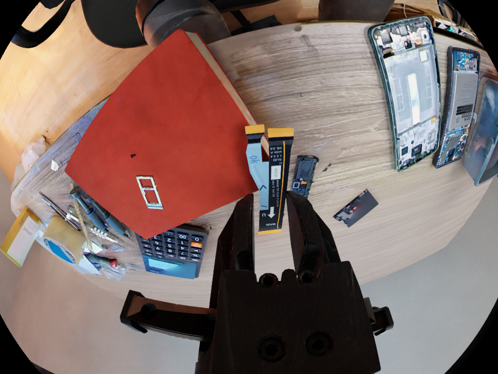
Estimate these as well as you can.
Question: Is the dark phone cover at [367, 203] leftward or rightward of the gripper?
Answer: My answer: right.

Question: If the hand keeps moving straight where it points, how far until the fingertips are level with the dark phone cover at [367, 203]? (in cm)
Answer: That'd be 6.7cm.

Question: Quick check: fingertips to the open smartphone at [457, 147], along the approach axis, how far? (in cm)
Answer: Something like 5.6cm.

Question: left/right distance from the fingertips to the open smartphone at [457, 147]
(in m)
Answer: 0.267m to the right, approximately.

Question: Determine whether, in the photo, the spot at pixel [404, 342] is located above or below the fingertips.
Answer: In the photo, the spot at pixel [404, 342] is below the fingertips.

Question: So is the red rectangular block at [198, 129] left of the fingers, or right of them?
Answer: My answer: left.

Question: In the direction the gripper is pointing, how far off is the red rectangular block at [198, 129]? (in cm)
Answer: 1.1cm along the approach axis.

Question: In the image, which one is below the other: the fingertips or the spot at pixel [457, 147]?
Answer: In the image, the fingertips are below the spot at pixel [457, 147].

